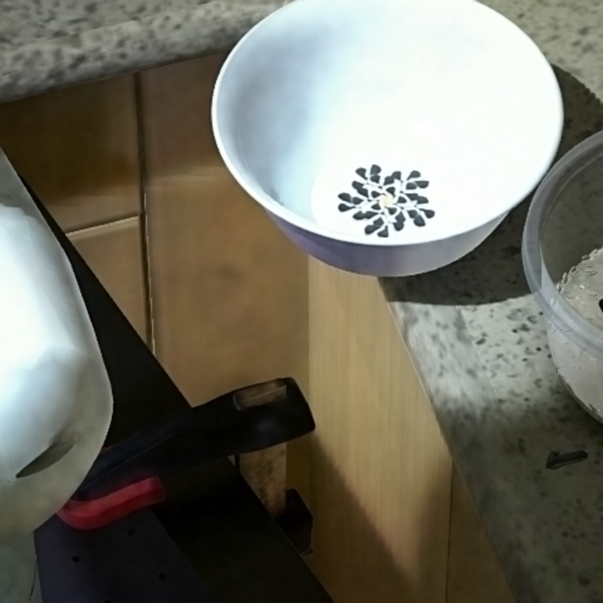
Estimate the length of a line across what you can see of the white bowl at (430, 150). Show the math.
True span: about 14.5 cm
Edges: (215, 138), (561, 138)
Apparent span = 561 - 215 = 346 px
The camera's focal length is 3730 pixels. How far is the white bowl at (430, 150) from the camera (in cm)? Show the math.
Distance = focal length * true span / apparent span = 3730 * 14.5 / 346 = 156.3 cm
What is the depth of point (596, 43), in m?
1.690
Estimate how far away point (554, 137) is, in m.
1.566
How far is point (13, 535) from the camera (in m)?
1.086
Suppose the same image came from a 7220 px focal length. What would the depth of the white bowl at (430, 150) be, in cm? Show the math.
Distance = focal length * true span / apparent span = 7220 * 14.5 / 346 = 302.6 cm
